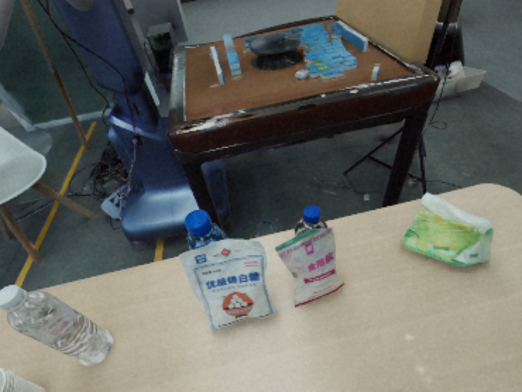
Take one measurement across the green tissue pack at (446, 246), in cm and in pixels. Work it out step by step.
Actual size ≈ 7.8 cm
Edges: (443, 260), (452, 221)
Size in the image = √((452 - 443)² + (260 - 221)²) = 40 px
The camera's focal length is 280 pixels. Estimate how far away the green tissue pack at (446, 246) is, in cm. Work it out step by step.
Distance = focal length × actual size / size in the image = 280 × 7.8 / 40 = 54.6 cm
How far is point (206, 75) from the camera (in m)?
1.254
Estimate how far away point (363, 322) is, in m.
0.501
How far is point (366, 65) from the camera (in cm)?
111.5
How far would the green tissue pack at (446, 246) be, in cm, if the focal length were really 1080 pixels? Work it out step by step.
Distance = focal length × actual size / size in the image = 1080 × 7.8 / 40 = 210.6 cm
